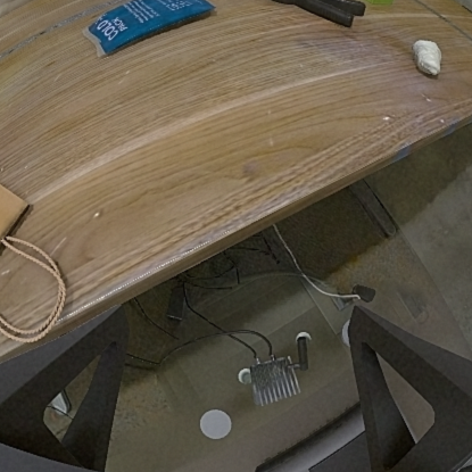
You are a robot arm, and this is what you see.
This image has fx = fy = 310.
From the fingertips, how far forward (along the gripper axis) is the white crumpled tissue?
It's 0.275m.
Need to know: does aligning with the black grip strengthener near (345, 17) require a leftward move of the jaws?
no
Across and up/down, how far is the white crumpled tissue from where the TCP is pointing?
0.233m to the right and 0.163m up should do it.
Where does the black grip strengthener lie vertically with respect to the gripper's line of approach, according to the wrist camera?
Jog 0.196m up.
